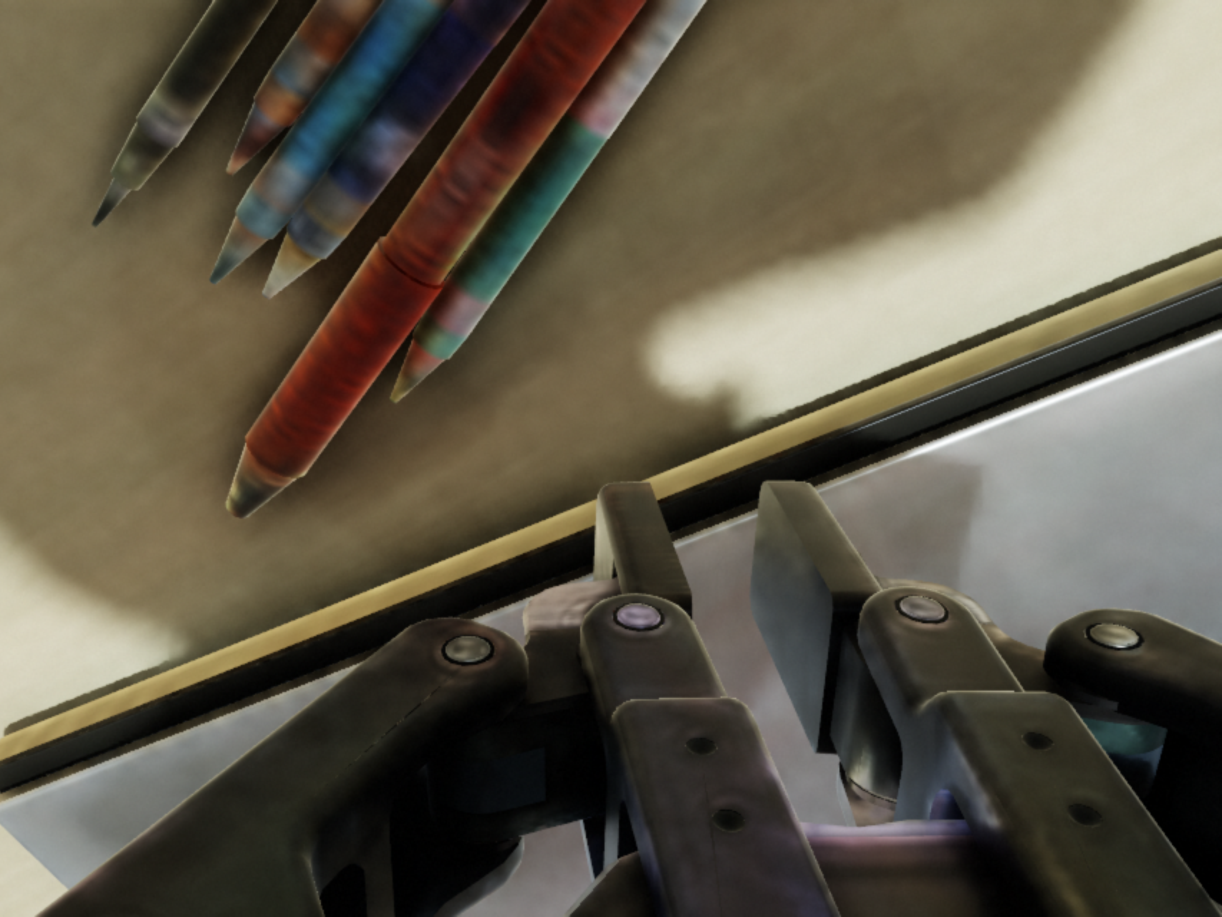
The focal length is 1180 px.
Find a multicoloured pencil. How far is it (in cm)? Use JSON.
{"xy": [317, 52], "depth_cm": 17.9}
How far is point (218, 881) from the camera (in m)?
0.088
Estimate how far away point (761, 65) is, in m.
0.190
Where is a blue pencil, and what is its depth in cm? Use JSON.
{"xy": [409, 25], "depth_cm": 17.7}
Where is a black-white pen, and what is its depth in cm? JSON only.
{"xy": [214, 49], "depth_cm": 17.8}
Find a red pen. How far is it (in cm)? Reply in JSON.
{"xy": [454, 222], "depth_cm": 18.9}
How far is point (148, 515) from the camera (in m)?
0.232
